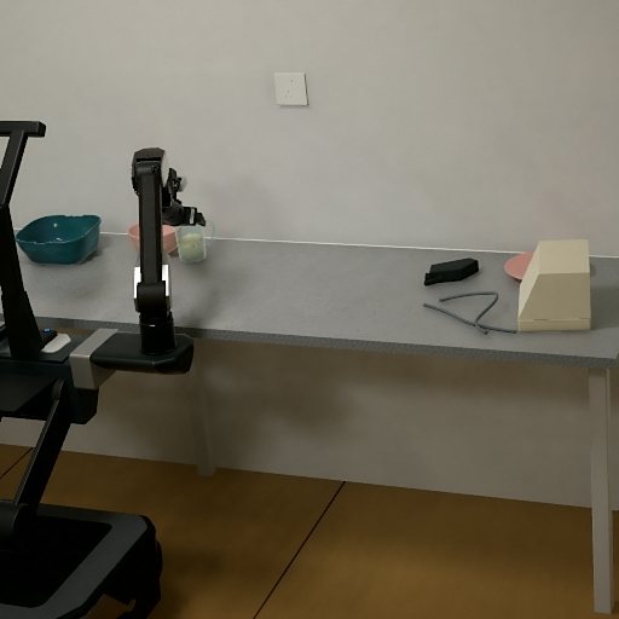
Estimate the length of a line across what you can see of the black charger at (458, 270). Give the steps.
Actual size ≈ 14.1 cm
Endpoints: (424, 276), (478, 267)
Size in pixels = √((478 - 424)² + (276 - 267)²) = 55 px
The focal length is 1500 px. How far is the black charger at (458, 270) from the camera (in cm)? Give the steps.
Distance from the camera = focal length × actual size / size in pixels = 1500 × 14.1 / 55 = 384.5 cm
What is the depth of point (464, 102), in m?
3.691
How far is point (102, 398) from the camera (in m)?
4.487
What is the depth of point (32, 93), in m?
4.136
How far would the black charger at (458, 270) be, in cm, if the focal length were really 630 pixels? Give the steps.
Distance from the camera = focal length × actual size / size in pixels = 630 × 14.1 / 55 = 161.5 cm
